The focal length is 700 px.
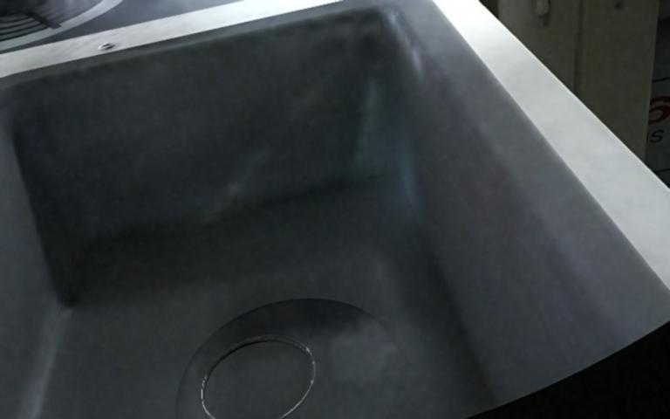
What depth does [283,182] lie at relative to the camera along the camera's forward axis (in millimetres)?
301

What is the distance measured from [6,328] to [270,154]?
0.121 metres

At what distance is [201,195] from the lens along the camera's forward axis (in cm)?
29.9

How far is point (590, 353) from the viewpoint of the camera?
0.124m

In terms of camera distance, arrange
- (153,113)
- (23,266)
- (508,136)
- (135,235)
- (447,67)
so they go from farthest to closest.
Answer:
1. (135,235)
2. (153,113)
3. (23,266)
4. (447,67)
5. (508,136)

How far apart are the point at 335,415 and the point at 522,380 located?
0.060 m

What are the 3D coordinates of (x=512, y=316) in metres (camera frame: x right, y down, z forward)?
(0.042, 0.025, 0.167)

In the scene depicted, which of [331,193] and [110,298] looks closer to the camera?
[110,298]

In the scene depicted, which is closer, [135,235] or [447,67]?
[447,67]

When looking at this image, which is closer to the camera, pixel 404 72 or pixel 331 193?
pixel 404 72

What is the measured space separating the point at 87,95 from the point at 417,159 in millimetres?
131

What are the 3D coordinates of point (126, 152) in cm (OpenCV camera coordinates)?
(-8.5, -2.3, 28.6)

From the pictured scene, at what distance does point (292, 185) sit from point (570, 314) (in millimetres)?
185

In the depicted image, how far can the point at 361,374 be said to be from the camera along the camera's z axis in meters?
0.214

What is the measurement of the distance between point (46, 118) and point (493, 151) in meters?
0.186

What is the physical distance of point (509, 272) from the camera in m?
0.165

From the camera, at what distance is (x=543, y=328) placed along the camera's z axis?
147mm

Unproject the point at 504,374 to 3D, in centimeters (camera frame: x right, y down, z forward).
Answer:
(4.4, 4.3, 18.2)

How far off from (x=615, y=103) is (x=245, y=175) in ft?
3.078

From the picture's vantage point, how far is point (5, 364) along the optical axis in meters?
0.220

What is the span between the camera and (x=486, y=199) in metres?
0.176

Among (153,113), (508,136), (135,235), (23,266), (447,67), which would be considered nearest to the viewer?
(508,136)

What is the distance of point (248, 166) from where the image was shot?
0.295m
